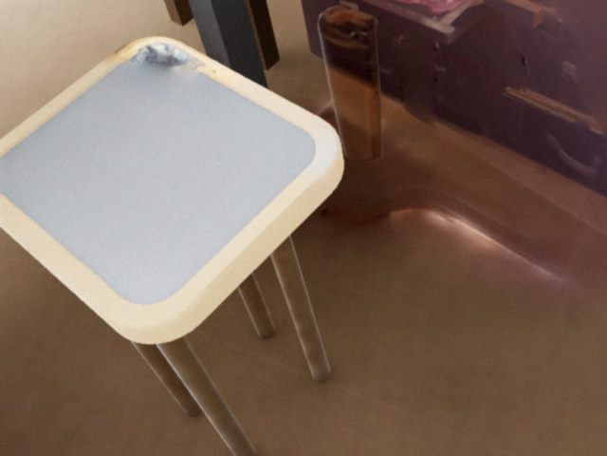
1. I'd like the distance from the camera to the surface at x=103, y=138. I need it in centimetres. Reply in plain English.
Roughly 87.7 cm.
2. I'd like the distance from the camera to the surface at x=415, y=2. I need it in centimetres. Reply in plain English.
Roughly 112.1 cm.
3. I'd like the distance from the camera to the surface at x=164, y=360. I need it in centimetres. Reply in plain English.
Roughly 104.9 cm.
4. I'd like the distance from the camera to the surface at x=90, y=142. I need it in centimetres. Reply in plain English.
Roughly 87.6 cm.
